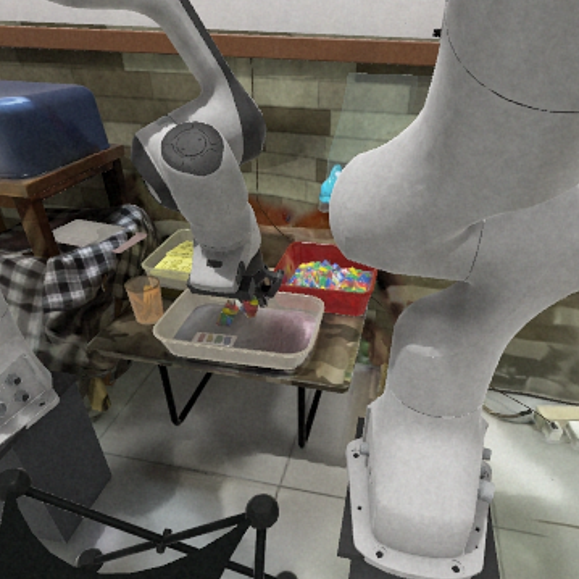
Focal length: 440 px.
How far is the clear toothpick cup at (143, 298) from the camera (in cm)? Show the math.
True span ≈ 9.1 cm
Endpoints: (140, 276), (148, 323)
Span in the image = sqrt((148 - 140)^2 + (323 - 276)^2) = 48 px
Depth = focal length * true span / span in the image = 440 * 9.1 / 48 = 83.4 cm
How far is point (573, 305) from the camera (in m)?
0.963
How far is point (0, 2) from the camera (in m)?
0.905
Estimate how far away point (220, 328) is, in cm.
81.1
